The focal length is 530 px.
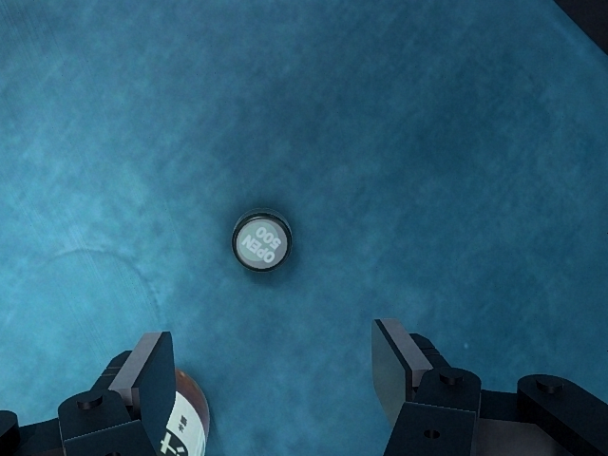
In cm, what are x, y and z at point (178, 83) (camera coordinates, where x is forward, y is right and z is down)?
(25.6, -6.1, -7.0)

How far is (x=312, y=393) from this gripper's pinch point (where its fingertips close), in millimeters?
150

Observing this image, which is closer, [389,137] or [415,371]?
[415,371]

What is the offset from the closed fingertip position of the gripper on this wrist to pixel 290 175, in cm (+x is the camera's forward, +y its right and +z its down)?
(11.6, 0.2, -6.5)

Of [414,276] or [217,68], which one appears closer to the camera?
[217,68]

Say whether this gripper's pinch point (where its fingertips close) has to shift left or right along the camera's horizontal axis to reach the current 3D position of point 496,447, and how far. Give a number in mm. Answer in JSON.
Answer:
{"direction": "right", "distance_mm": 47}

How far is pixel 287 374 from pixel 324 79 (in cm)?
15.7

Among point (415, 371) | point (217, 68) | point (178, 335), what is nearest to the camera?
point (415, 371)

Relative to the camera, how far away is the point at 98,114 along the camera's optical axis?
0.256m

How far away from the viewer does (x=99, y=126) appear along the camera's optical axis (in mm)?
257

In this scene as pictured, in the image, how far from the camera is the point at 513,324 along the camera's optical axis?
0.961ft

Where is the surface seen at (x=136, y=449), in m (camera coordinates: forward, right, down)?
(0.082, -0.026, 0.034)

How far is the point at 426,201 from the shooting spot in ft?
0.906

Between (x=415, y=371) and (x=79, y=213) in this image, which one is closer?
(x=415, y=371)

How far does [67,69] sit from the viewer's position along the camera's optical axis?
25.1 centimetres

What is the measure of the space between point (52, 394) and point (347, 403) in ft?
0.519

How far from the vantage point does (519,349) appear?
296 millimetres

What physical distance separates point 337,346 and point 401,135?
0.117 meters

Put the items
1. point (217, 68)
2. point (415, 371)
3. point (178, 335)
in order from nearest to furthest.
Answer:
1. point (415, 371)
2. point (217, 68)
3. point (178, 335)

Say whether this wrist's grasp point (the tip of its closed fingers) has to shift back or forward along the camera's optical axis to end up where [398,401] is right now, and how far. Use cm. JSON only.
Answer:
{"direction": "back", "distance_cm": 2.7}

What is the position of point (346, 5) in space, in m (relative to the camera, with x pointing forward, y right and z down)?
(0.255, 0.020, -0.107)

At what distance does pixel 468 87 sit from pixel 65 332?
242mm

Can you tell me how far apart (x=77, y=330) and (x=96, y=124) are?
10.6 cm

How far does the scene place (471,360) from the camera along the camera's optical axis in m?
0.295

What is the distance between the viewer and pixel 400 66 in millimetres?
262

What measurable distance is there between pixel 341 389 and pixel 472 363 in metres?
0.075

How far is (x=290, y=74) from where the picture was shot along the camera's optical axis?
0.259m
